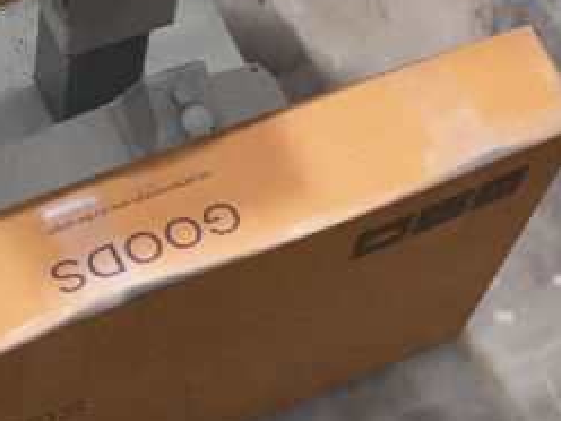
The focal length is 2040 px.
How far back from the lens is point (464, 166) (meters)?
2.51 meters

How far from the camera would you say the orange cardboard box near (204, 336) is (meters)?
2.62 meters

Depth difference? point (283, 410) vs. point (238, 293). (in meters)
0.61 meters

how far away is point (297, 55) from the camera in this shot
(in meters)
3.43 meters

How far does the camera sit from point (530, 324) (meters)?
3.26 meters

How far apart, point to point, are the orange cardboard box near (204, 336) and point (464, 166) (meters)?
0.40 meters

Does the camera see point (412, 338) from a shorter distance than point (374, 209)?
nope

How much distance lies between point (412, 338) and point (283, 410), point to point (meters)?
0.23 meters

